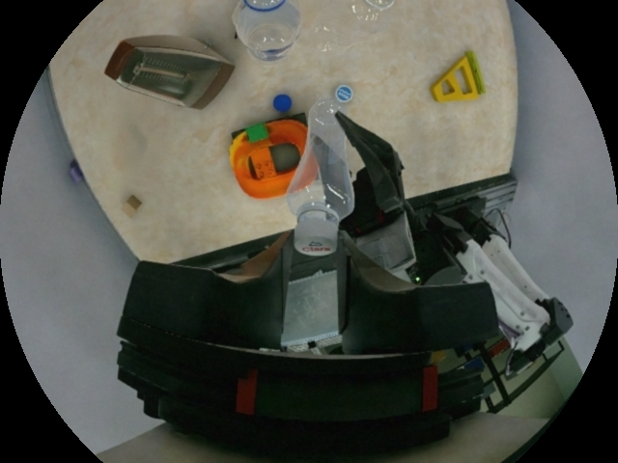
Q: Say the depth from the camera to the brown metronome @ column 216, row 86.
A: About 24.3 cm
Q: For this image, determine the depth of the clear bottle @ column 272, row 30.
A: About 11.2 cm
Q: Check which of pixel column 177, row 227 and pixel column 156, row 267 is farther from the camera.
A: Pixel column 177, row 227
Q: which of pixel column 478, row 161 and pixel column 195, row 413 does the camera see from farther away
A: Pixel column 478, row 161
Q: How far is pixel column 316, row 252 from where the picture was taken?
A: About 15.0 cm
